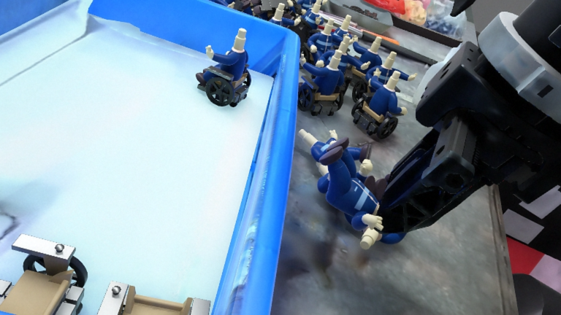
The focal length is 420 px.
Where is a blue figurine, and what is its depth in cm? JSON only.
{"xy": [341, 165], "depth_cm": 22.9}
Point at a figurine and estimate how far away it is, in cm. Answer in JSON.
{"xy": [276, 20], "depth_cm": 46.4}
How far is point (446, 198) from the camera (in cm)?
19.7
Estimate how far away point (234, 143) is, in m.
0.323
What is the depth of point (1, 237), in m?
0.199
